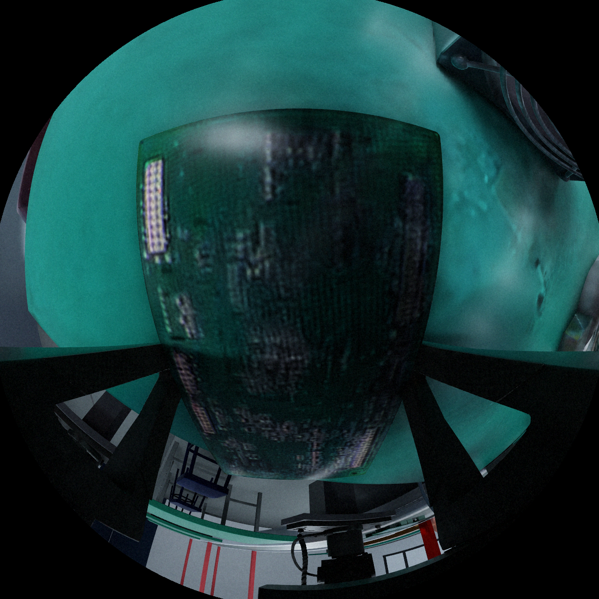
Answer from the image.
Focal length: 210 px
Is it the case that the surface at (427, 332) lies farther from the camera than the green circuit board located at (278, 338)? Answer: yes
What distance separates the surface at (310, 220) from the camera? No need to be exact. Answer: In camera coordinates, the surface at (310, 220) has a depth of 5 centimetres.
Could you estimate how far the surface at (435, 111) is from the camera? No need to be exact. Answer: Relative to the camera, the surface at (435, 111) sits at a depth of 5 centimetres.
